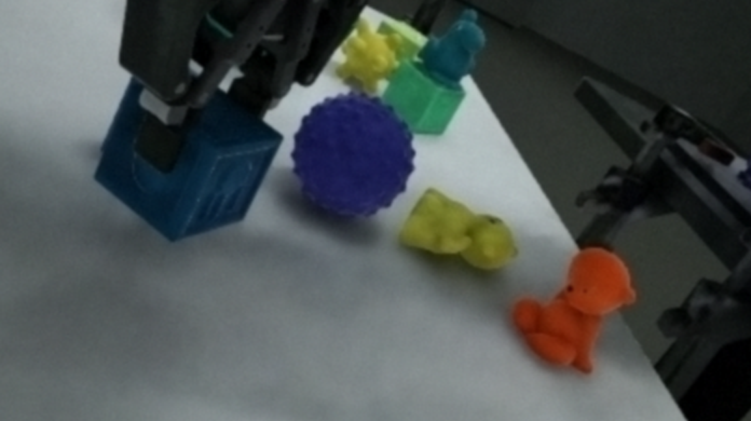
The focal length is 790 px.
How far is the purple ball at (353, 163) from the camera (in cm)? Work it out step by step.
Physical size ≈ 8.0 cm
Edge pixels: (345, 95), (360, 213)
Size in pixels = √((360 − 345)² + (213 − 95)²) = 119 px
Distance from the camera = focal length × physical size / size in pixels = 790 × 8.0 / 119 = 53.1 cm
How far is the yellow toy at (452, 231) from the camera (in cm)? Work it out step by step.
Physical size ≈ 8.4 cm
Edge pixels: (411, 212), (510, 258)
Size in pixels = √((510 − 411)² + (258 − 212)²) = 109 px
Distance from the camera = focal length × physical size / size in pixels = 790 × 8.4 / 109 = 60.9 cm
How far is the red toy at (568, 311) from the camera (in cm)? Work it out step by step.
Physical size ≈ 8.4 cm
Edge pixels: (541, 357), (605, 250)
Size in pixels = √((605 − 541)² + (357 − 250)²) = 125 px
Distance from the camera = focal length × physical size / size in pixels = 790 × 8.4 / 125 = 53.1 cm
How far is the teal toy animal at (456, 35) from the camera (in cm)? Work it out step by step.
Physical size ≈ 7.6 cm
Edge pixels: (436, 81), (468, 11)
Size in pixels = √((468 − 436)² + (81 − 11)²) = 77 px
Distance from the camera = focal length × physical size / size in pixels = 790 × 7.6 / 77 = 78.0 cm
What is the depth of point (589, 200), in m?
0.783
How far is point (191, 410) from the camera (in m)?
0.335
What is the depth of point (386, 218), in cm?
58.7
